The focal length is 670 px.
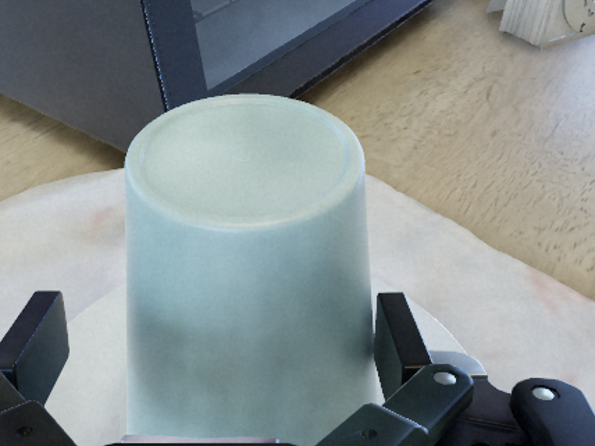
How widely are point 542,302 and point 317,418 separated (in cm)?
16.2

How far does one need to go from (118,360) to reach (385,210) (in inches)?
6.04

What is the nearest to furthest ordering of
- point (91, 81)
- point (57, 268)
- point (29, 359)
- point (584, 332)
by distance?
point (29, 359) → point (584, 332) → point (57, 268) → point (91, 81)

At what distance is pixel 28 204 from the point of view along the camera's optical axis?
343 mm

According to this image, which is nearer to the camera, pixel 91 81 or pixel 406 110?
pixel 91 81

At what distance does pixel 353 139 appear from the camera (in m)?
0.162

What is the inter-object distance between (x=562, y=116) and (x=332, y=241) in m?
0.336

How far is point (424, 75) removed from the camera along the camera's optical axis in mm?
474

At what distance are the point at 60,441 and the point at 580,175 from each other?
341 mm

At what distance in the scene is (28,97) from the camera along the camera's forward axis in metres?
0.383

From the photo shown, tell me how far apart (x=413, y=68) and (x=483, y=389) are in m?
0.366

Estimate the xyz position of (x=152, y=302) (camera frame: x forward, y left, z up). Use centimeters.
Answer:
(15.7, 3.4, -1.9)

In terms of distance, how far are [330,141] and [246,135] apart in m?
0.020

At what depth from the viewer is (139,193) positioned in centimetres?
14.5

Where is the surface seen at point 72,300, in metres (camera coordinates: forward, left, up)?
(0.297, 0.100, -0.035)

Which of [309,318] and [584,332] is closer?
[309,318]

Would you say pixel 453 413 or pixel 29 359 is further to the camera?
pixel 29 359

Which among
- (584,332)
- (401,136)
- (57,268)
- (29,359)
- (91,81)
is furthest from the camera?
(401,136)

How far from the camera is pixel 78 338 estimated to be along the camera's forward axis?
26.2cm

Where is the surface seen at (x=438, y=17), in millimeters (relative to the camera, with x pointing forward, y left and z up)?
(552, -115, 168)

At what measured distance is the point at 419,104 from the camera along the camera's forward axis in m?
0.442

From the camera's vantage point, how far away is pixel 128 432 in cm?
20.7

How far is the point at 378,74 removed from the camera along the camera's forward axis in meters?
0.474
